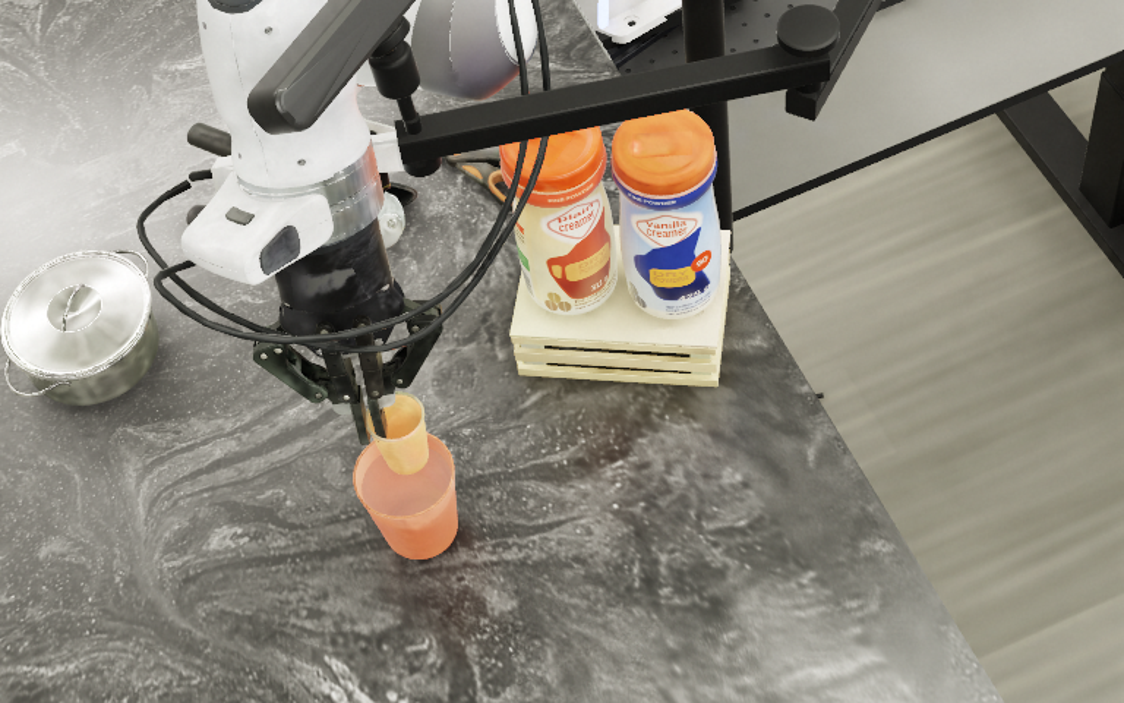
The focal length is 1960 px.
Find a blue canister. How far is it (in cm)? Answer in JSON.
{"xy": [681, 254], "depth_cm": 142.7}
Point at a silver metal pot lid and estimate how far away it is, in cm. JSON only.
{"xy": [97, 317], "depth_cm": 154.8}
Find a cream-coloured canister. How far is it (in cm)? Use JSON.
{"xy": [575, 281], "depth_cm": 147.0}
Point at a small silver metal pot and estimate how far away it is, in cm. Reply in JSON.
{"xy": [73, 393], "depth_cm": 155.3}
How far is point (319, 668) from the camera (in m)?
1.429
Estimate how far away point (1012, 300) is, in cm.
271.9
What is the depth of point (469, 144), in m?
1.161
